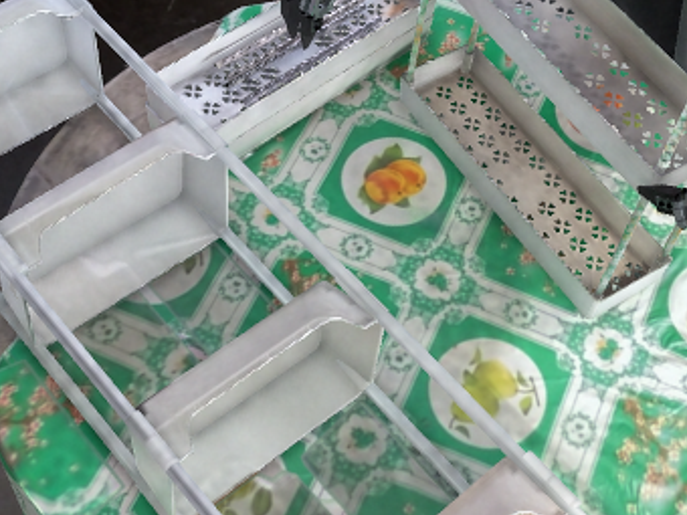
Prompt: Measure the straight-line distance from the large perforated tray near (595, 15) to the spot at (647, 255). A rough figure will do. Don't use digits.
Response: twenty-six centimetres

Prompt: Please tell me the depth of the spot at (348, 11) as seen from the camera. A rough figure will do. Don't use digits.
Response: one hundred thirty-five centimetres

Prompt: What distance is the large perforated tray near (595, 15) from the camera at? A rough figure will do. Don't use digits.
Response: one hundred thirteen centimetres

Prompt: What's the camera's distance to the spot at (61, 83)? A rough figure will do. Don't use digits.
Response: one hundred thirty centimetres

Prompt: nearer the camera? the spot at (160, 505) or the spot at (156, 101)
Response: the spot at (160, 505)

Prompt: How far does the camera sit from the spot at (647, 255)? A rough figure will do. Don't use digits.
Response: one hundred twenty-three centimetres

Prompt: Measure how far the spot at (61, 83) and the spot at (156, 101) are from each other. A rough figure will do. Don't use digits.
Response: fourteen centimetres

